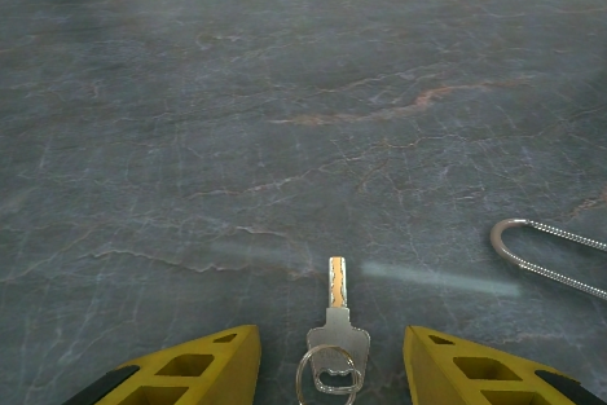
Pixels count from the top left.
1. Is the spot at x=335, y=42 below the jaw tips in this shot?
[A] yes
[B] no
B
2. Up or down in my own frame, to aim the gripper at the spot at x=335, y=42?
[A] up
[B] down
A
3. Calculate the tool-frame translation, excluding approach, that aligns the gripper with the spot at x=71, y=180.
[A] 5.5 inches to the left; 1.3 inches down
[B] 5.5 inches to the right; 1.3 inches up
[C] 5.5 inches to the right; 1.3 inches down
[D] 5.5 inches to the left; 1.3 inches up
D
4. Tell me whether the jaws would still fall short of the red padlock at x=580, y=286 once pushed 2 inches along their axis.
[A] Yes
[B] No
B
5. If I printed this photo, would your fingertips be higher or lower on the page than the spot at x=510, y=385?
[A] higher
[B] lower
A
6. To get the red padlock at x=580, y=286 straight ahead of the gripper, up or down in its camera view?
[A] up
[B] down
A
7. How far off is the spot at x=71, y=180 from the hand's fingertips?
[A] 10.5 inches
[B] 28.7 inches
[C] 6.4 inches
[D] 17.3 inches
C
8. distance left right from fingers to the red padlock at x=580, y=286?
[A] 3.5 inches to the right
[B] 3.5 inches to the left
A
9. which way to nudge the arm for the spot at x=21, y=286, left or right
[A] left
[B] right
A
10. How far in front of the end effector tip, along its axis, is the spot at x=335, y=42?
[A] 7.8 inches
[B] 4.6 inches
A
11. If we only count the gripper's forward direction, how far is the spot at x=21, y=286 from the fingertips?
0.9 inches
